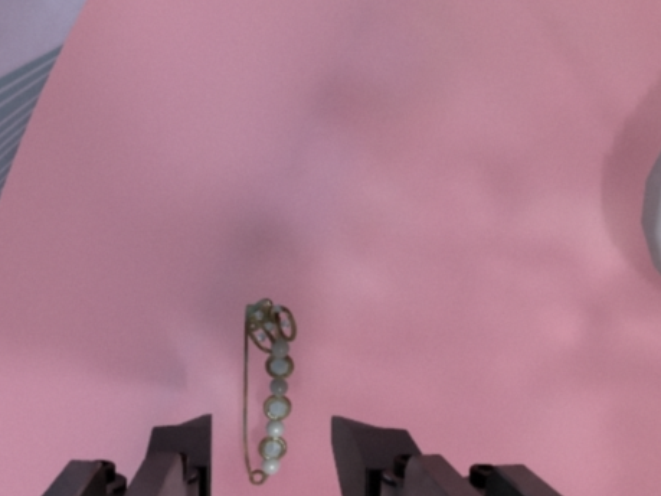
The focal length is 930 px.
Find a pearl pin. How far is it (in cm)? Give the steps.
Pixel: (270, 313)
Edge pixels: (243, 391), (286, 392)
Size in pixels = √((286 - 243)² + (392 - 391)²) = 43 px
Physical size ≈ 1.2 cm
Distance = focal length × physical size / size in pixels = 930 × 1.2 / 43 = 26.0 cm
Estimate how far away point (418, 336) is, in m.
0.250
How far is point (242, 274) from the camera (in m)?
0.246
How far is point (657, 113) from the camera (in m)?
0.234
